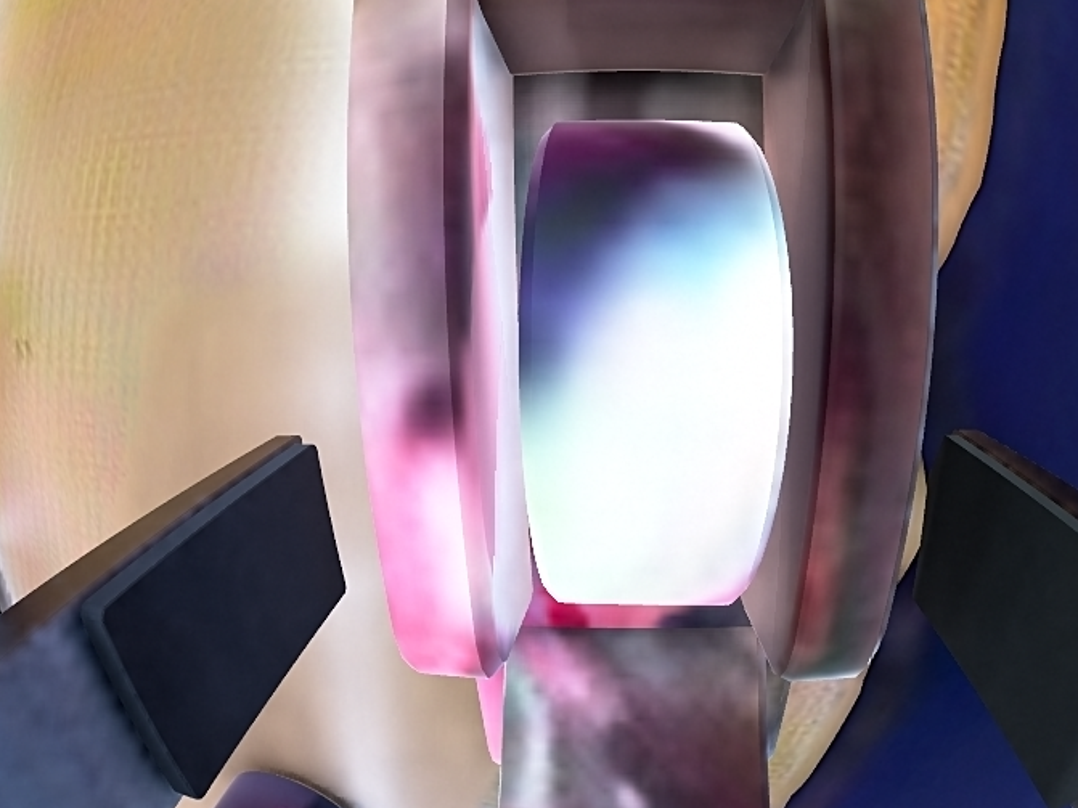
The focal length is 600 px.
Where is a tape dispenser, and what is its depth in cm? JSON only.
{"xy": [673, 280], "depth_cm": 3.6}
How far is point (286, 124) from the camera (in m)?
0.10
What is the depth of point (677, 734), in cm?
8.6
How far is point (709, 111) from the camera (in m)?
0.07
